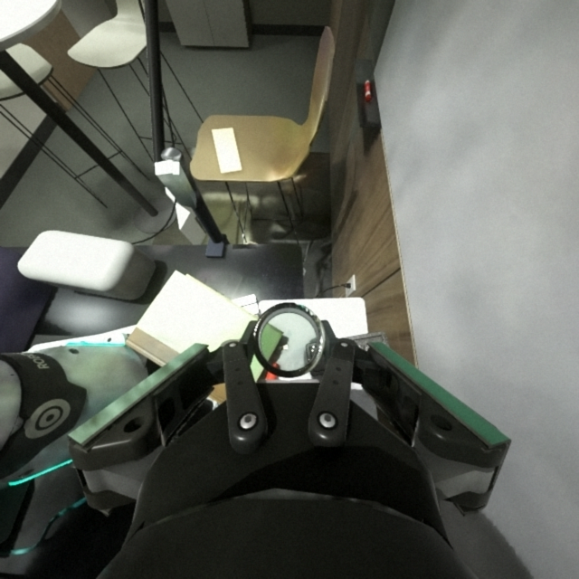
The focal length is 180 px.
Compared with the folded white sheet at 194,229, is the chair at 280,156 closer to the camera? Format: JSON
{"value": true}
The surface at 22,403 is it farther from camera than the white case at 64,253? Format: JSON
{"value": false}
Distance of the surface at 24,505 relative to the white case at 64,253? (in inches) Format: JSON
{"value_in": 16.2}
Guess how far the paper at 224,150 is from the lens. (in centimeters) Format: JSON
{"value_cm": 81.3}
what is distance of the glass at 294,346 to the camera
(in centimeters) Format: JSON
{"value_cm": 19.1}
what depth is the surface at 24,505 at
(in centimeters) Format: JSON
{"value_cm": 29.6}
